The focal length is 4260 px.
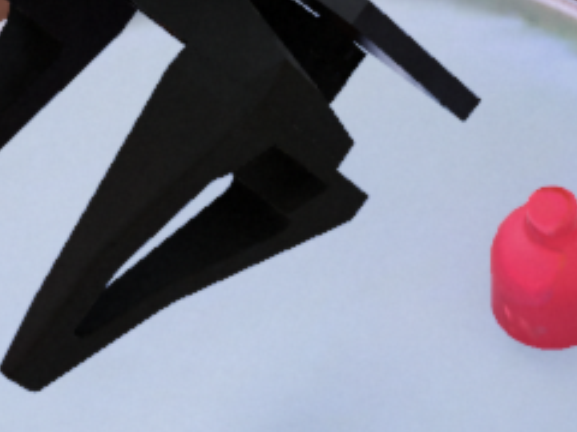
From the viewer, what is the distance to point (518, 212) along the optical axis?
3.164ft

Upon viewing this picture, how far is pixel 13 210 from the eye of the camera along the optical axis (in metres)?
1.007

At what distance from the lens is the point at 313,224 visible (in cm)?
86.0

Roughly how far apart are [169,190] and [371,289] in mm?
176

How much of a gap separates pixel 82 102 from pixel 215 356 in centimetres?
8.3

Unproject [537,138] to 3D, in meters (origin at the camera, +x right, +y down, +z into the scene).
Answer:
(0.059, -0.019, 1.013)

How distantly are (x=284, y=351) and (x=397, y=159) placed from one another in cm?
6.1

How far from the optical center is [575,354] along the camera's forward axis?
3.197ft

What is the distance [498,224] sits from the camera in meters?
0.998

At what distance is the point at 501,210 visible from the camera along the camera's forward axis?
39.39 inches

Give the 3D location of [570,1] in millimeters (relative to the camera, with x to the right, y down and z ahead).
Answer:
(68, -52, 1024)

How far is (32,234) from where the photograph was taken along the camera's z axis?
100.2 centimetres

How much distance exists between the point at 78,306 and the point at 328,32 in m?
0.077

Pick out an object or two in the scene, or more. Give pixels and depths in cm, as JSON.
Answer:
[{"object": "small red bottle", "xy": [568, 284], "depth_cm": 95.7}]

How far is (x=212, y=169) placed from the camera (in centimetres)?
81.9
